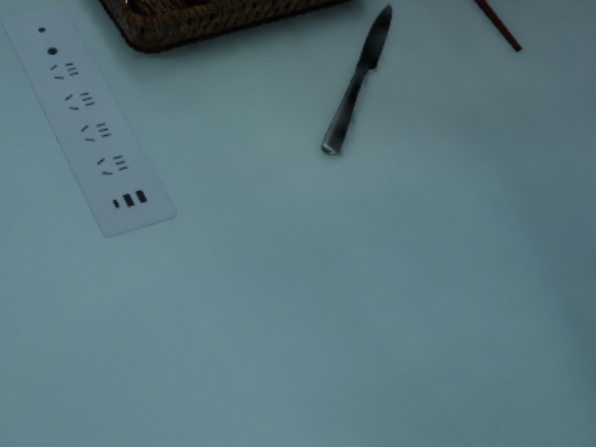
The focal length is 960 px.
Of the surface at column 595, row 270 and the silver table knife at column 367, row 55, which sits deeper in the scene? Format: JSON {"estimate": "silver table knife at column 367, row 55"}
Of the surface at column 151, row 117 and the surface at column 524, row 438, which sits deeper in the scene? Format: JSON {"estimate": "surface at column 151, row 117"}
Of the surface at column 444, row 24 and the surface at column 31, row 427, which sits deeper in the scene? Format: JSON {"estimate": "surface at column 444, row 24"}
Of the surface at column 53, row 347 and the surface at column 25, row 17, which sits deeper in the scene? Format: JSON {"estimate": "surface at column 25, row 17"}
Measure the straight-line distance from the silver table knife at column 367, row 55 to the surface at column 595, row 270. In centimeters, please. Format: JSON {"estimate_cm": 28.6}
